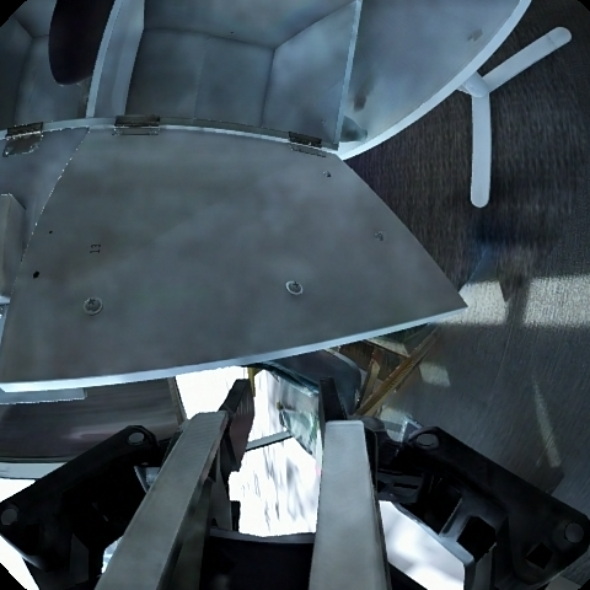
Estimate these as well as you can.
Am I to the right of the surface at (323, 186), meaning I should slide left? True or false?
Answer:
false
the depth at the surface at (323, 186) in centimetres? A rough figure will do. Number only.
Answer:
24
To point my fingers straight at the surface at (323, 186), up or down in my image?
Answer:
up
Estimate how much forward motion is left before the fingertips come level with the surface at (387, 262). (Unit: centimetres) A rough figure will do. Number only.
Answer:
9
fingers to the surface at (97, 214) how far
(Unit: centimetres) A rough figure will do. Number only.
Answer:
14
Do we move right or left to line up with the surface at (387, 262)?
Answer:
right
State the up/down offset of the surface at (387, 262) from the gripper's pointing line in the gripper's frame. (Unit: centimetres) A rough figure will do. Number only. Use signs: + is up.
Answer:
5
